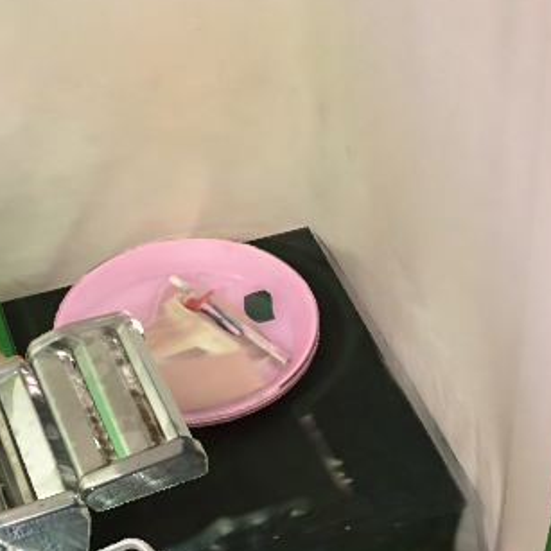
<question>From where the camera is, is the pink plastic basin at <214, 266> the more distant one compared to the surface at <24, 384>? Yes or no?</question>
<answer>Yes.</answer>
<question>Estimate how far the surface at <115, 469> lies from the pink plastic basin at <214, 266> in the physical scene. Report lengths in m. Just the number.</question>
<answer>0.41</answer>
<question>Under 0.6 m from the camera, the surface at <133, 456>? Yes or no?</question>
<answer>No.</answer>
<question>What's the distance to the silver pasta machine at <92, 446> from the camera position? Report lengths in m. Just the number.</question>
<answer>1.32</answer>
